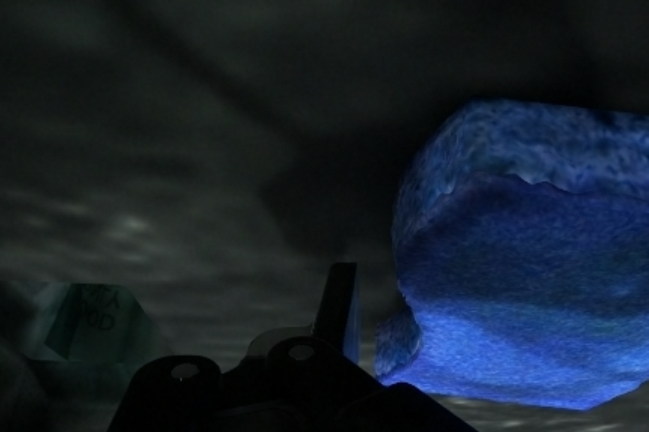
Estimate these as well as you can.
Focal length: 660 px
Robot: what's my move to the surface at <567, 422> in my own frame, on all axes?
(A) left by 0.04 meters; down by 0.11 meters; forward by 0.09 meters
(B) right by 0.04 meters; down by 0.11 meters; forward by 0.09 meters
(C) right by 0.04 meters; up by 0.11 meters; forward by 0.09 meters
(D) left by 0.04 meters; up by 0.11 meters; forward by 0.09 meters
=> (B) right by 0.04 meters; down by 0.11 meters; forward by 0.09 meters
